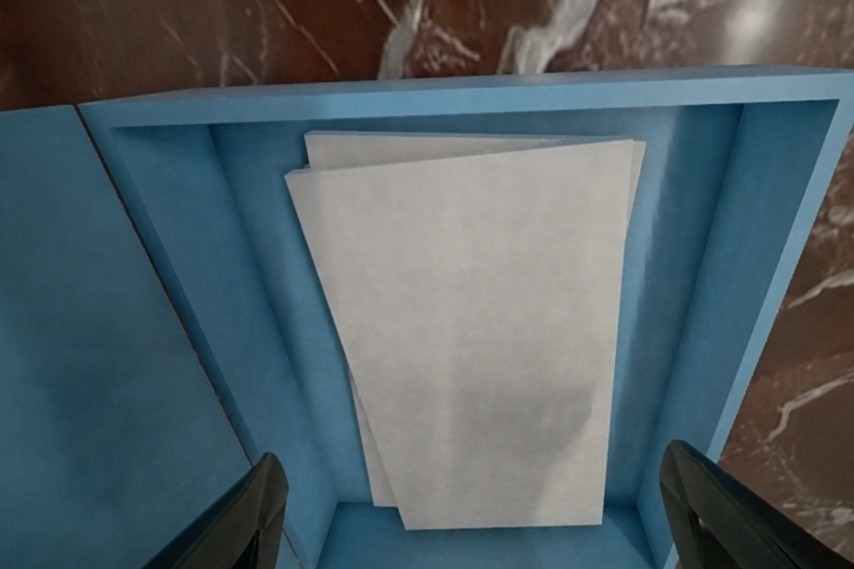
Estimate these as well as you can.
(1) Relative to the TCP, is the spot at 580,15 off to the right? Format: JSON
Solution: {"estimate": true}
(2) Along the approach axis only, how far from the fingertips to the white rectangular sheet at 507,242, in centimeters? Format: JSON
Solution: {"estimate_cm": 2.8}
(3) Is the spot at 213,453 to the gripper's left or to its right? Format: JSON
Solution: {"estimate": "left"}
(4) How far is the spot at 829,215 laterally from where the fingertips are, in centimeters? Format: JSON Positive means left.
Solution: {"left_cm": -10.0}
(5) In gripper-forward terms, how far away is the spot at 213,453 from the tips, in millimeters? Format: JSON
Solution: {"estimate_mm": 14}
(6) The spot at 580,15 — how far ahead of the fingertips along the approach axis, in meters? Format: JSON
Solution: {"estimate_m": 0.046}
